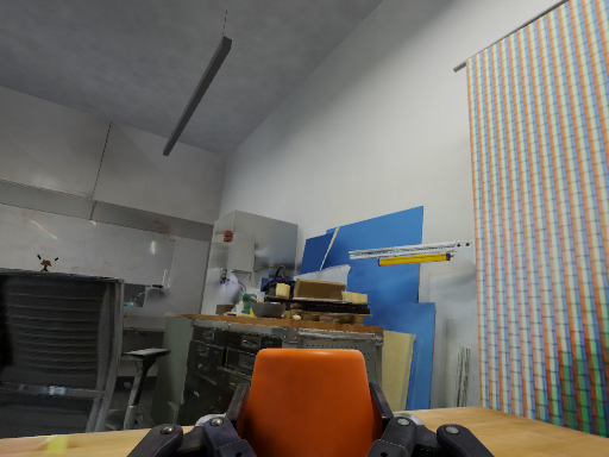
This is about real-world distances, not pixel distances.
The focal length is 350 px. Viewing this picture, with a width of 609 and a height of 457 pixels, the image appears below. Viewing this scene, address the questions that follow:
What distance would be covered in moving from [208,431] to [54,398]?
1.485 metres

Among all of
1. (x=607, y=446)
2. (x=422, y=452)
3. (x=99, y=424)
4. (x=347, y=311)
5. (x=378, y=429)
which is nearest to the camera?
(x=422, y=452)

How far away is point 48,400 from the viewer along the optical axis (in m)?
1.245

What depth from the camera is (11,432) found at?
3.928 feet

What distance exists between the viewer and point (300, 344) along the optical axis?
4.550ft

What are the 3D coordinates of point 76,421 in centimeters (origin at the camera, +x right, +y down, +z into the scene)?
(-79.7, 67.6, 124.1)

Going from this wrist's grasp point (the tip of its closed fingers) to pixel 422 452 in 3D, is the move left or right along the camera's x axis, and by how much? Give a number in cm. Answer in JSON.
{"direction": "right", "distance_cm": 4.5}

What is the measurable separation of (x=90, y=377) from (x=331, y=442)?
146.7cm

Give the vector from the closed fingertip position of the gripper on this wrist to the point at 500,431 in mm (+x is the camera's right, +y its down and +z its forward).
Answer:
(442, 366, 604)

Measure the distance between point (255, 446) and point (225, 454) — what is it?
3.7cm

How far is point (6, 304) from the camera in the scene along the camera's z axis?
130.9 cm

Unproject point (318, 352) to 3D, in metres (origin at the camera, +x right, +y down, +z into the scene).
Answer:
(0.006, 0.058, 0.165)

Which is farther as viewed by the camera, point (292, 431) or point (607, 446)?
point (607, 446)

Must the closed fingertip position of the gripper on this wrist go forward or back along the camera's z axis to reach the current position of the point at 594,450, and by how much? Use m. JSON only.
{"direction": "forward", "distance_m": 0.512}

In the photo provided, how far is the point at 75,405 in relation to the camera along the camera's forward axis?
125.8cm

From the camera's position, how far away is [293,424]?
15.1 cm

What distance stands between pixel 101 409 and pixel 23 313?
0.459 meters

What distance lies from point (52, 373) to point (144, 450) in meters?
1.488

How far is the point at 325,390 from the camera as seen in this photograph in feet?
0.515

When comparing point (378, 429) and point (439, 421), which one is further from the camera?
point (439, 421)

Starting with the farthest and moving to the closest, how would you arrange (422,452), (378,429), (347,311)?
(347,311), (378,429), (422,452)

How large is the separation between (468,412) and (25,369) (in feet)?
4.850

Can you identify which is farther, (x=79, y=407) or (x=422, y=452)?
(x=79, y=407)

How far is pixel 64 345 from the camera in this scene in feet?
4.267

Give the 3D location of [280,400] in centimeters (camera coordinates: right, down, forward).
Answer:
(-1.1, 7.6, 15.7)

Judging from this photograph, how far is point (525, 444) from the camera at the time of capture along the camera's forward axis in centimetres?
71.7

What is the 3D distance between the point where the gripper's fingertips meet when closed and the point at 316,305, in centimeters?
141.0
